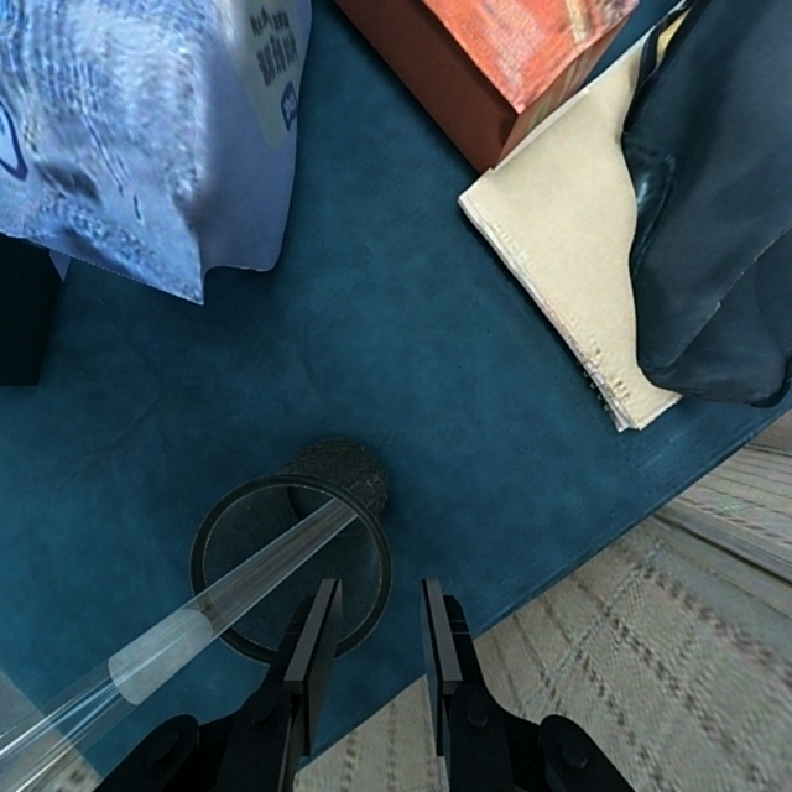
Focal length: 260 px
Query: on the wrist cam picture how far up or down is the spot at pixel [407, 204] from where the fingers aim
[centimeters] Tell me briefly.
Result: Should be 22.2 cm up.
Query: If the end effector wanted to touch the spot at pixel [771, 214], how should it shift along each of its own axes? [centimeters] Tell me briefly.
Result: Shift 20.2 cm right, 17.5 cm up and 4.8 cm forward.
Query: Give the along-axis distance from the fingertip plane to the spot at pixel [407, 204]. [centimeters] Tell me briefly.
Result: 11.3 cm.
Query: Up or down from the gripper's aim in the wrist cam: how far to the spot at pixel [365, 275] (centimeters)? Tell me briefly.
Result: 17.0 cm up relative to the gripper axis.
